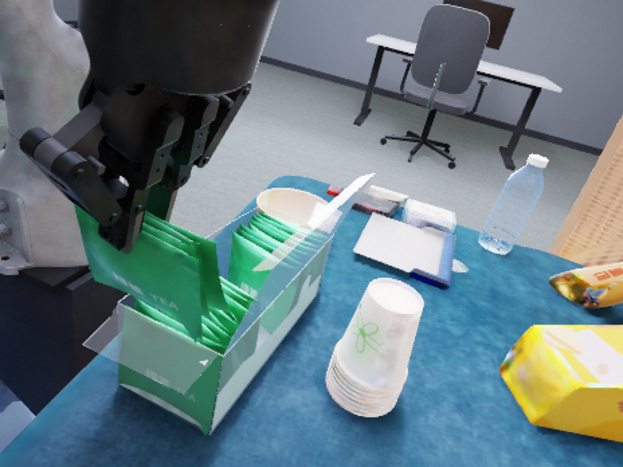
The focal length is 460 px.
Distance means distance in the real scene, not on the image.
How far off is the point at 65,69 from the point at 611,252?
1.000 metres

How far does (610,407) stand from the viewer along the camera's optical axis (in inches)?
18.00

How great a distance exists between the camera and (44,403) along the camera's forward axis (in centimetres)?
61.5

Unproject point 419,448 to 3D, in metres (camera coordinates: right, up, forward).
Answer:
(0.098, -0.195, 0.419)

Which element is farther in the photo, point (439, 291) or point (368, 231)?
point (368, 231)

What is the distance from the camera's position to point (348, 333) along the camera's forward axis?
431mm

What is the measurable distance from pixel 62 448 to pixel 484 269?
2.033 feet

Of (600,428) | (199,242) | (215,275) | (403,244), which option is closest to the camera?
(199,242)

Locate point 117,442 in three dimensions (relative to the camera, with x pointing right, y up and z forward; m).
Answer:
(-0.152, -0.164, 0.364)

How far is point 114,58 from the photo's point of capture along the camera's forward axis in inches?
6.66

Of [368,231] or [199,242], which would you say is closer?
[199,242]

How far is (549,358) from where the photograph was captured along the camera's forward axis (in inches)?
19.19

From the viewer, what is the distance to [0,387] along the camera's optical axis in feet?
1.718

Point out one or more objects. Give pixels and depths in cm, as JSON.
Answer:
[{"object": "yellow snack package", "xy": [619, 400], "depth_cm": 45.4}, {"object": "box", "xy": [180, 365], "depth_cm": 32.8}]

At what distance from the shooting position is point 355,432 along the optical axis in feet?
1.375

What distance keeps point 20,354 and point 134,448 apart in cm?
32.6

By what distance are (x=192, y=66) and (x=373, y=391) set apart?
13.32 inches

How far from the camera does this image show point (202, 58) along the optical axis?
0.169m
